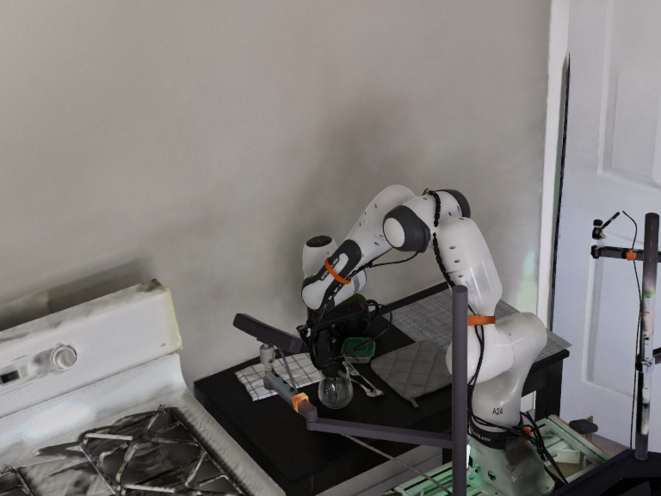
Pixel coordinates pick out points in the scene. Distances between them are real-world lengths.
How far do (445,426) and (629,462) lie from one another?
0.568 m

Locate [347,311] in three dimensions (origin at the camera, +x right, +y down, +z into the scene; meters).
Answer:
(0.043, 0.163, 3.082)

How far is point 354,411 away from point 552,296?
43.56 inches

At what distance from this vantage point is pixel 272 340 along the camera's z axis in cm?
241.0

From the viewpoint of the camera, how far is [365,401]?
3.128 m

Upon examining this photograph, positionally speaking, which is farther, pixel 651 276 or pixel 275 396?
pixel 275 396

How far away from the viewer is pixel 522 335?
2.634 m

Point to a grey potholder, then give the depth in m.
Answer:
(400, 372), 3.219 m

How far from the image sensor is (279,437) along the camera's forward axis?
9.892 ft

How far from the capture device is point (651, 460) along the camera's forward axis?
271.2cm

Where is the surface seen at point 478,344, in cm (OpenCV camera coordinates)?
(31.9, 20.7, 258.5)

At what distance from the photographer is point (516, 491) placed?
2699 mm

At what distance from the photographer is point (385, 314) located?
11.441ft

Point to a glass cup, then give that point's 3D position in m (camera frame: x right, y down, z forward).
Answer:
(339, 392), at (0.023, 0.368, 3.058)

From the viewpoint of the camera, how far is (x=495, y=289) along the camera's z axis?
261.4 centimetres

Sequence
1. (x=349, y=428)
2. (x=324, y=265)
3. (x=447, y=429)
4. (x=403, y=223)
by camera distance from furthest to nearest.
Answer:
(x=447, y=429) → (x=324, y=265) → (x=403, y=223) → (x=349, y=428)

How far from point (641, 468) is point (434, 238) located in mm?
699

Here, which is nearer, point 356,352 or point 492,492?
point 492,492

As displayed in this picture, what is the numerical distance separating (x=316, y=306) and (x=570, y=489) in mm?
752
